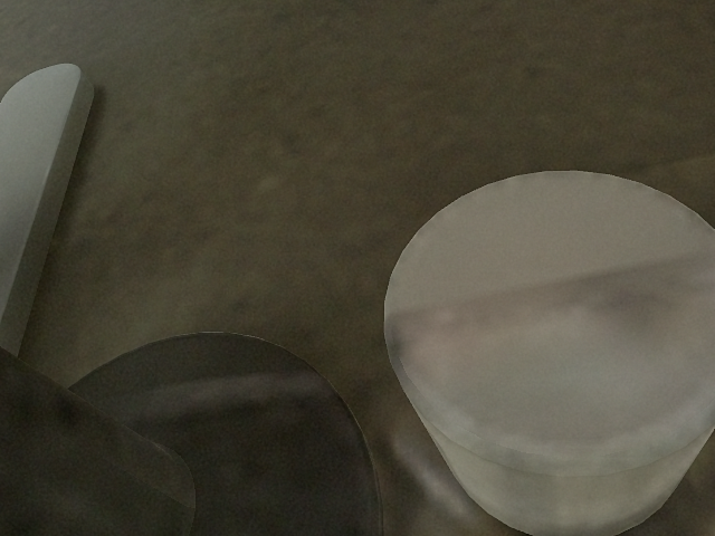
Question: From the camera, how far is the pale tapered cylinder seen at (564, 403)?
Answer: 17.0 centimetres

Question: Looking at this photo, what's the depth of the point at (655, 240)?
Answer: 19.3 centimetres

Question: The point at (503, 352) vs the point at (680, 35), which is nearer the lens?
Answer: The point at (503, 352)

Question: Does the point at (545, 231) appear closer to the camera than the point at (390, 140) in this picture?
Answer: Yep

